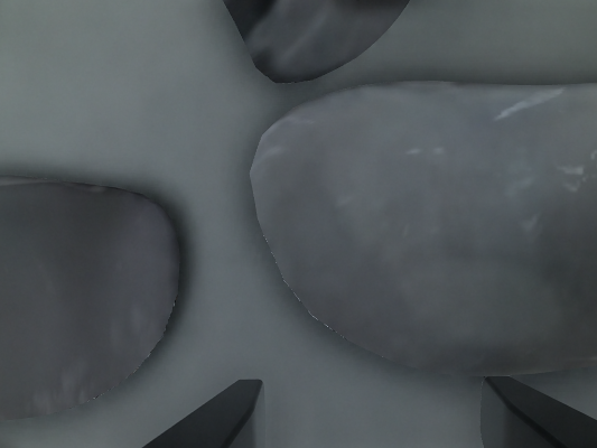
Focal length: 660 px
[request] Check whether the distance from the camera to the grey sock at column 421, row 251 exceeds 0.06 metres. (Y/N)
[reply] Y
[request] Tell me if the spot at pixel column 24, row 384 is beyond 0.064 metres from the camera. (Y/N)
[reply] Y
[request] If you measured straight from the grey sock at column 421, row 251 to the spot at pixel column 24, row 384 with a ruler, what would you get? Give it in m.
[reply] Just about 0.089 metres.
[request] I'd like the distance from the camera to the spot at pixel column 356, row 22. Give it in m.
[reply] Roughly 0.144 metres.
